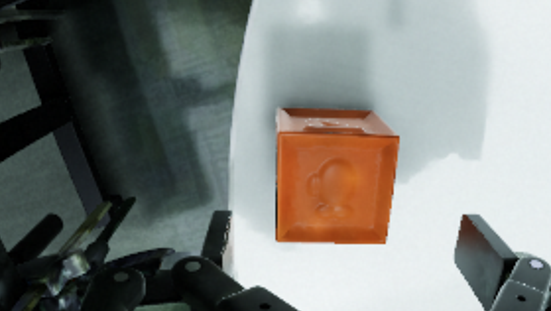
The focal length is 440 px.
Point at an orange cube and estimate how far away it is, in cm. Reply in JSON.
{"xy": [347, 170], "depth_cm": 19.4}
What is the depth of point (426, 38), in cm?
21.6
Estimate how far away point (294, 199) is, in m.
0.202
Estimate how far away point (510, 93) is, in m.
0.225
